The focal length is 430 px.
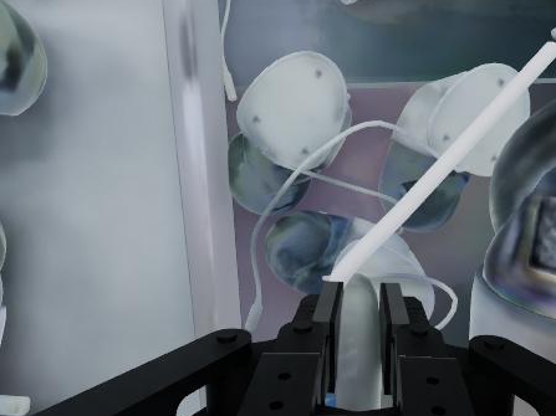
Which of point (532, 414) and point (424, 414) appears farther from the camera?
point (532, 414)

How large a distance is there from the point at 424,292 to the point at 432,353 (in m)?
0.214

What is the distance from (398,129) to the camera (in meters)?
0.290

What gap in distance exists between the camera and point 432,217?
1.209ft

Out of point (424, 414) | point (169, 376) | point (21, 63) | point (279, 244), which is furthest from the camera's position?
point (279, 244)

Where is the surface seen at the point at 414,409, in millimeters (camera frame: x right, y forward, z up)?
(23, 70, -34)

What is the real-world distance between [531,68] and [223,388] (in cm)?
16.0

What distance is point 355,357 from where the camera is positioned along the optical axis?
126 mm

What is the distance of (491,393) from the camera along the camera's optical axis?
9.4 cm

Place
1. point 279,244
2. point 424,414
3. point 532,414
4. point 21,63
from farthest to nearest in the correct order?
point 279,244 → point 21,63 → point 532,414 → point 424,414

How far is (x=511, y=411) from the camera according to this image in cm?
9.5

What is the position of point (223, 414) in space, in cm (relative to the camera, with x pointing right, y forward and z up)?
(-1.3, 10.8, -5.0)

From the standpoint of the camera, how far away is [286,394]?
7.7cm

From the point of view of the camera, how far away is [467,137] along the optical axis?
0.157 metres

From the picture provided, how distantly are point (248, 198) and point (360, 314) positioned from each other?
0.264m

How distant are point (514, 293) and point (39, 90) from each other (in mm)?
291

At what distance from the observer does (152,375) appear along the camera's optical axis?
0.097 meters

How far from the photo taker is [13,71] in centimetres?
27.1

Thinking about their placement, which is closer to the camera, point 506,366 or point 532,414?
point 506,366

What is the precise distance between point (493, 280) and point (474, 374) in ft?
0.177

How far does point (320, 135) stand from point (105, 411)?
24.4cm

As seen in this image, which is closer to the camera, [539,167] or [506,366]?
[506,366]

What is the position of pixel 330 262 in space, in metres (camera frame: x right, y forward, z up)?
(0.046, 0.365, -0.047)
